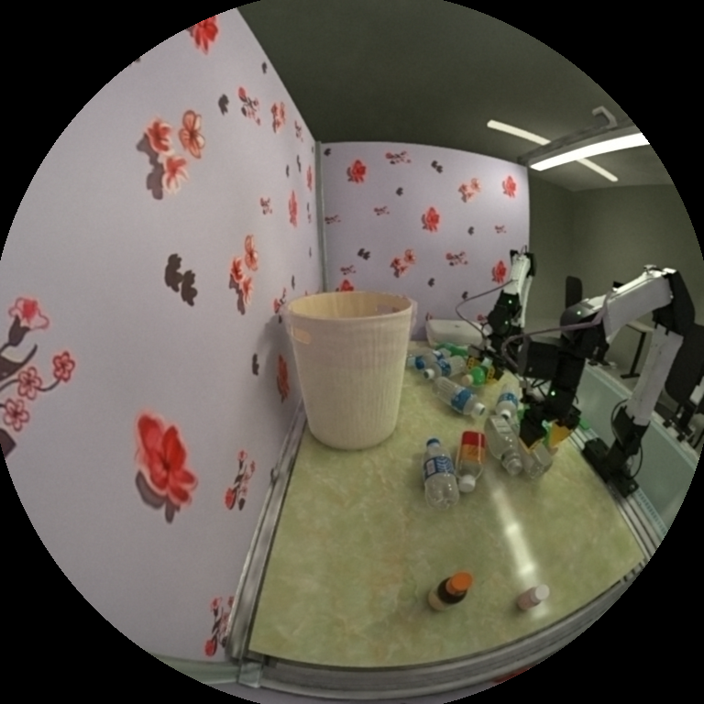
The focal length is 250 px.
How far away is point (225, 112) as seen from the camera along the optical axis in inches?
8.69

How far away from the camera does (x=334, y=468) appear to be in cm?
47.3

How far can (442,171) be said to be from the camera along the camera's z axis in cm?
88.0

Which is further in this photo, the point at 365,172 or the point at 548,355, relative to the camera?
the point at 365,172

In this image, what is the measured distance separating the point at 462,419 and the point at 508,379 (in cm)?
32.1

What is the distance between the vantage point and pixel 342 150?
0.86m

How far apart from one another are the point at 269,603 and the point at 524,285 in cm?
109.2

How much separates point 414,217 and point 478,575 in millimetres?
1194

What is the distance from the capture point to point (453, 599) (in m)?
0.17

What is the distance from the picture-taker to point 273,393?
519mm

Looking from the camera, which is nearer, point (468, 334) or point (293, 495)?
point (293, 495)

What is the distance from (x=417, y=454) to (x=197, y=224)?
568mm

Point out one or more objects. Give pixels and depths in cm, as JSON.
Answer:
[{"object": "clear plastic bottle", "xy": [438, 370], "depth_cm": 75.3}, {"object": "bin", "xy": [355, 416], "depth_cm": 47.7}, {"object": "container", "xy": [321, 318], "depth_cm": 39.0}]

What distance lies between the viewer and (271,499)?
0.41 metres

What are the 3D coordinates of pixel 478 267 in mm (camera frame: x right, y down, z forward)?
(602, -405, 1046)

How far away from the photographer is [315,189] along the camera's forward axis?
910 millimetres

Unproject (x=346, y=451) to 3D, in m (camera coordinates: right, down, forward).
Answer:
(-0.013, 0.218, 0.520)

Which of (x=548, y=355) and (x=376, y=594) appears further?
(x=548, y=355)
